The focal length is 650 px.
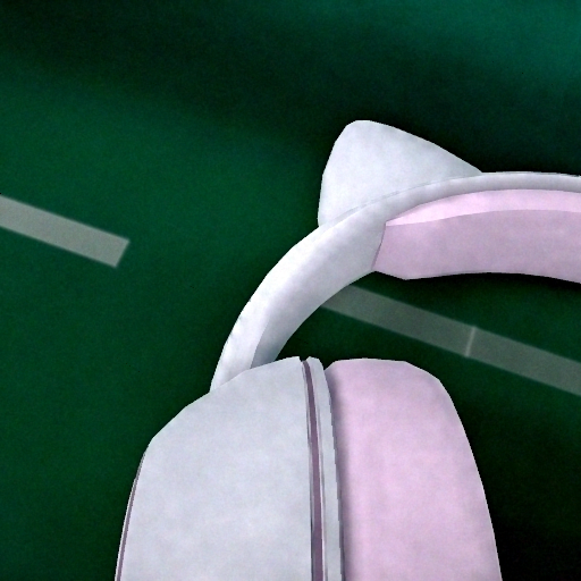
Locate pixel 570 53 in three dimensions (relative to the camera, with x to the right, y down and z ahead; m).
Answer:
(0.105, -0.089, 0.242)

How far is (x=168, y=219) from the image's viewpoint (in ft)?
0.70

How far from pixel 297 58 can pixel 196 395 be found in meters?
0.13

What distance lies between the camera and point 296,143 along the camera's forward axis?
0.23 m

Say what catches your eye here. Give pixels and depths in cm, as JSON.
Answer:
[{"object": "white pink cat ear headphones", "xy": [389, 429], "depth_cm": 11.1}]

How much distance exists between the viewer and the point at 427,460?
107 mm

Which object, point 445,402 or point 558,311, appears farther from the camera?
point 558,311

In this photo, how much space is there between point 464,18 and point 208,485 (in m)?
0.21

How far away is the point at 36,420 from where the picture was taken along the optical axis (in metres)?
0.19

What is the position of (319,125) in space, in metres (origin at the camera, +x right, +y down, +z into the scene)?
(0.010, -0.058, 0.229)

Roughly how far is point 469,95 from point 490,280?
0.07 meters

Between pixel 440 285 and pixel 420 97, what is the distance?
0.07m

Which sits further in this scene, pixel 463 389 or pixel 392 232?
pixel 463 389

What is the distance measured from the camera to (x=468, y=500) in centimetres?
10.3

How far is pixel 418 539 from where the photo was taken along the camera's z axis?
9.8 cm

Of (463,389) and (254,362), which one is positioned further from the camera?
(463,389)

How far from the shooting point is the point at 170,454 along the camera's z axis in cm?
11.7

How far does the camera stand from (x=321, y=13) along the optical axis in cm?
24.9
